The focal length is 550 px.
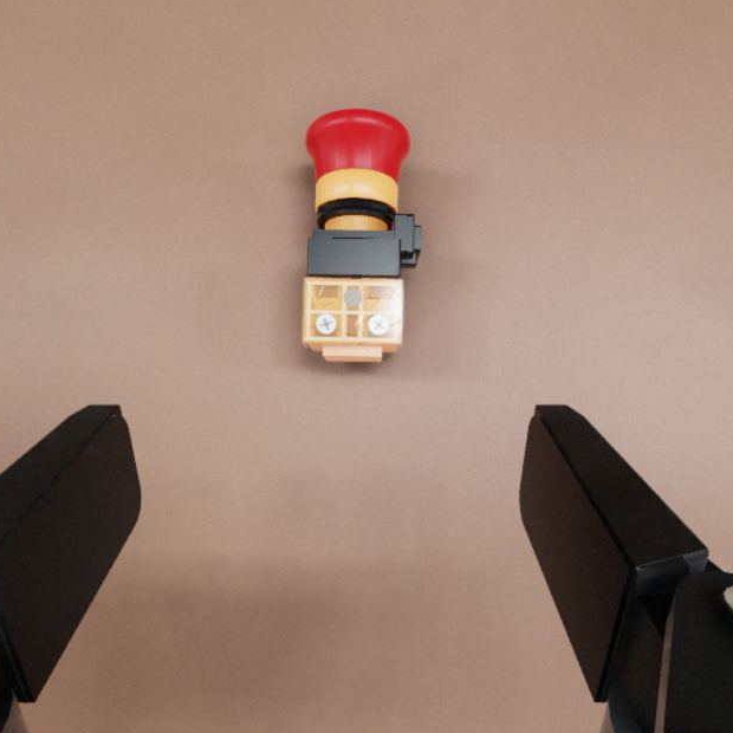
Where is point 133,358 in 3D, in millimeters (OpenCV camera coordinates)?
(-90, -3, 210)

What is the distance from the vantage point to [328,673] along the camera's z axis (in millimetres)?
195

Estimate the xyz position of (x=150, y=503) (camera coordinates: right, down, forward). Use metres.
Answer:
(-0.080, 0.051, 0.203)

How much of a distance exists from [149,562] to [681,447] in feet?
0.660

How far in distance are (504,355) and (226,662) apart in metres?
0.151

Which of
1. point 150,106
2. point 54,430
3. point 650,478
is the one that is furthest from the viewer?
point 150,106

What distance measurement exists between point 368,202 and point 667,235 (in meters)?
0.121

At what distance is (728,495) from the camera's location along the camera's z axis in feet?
0.662

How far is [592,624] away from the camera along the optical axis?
0.225ft

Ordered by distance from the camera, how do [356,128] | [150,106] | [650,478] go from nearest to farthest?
1. [356,128]
2. [650,478]
3. [150,106]

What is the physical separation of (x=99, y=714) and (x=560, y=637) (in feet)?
0.546

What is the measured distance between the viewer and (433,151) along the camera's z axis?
22.0cm

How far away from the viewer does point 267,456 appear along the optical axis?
0.672ft

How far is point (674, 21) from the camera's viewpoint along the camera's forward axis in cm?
22.7

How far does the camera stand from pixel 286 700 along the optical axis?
194 mm

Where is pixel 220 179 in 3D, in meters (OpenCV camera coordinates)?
(-0.059, -0.075, 0.219)

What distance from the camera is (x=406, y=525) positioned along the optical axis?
201 mm

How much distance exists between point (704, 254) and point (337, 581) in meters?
0.187

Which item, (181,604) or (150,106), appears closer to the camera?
(181,604)

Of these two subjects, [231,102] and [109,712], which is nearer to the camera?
[109,712]

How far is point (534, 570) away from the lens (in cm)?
19.9

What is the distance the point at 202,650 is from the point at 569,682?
0.131m
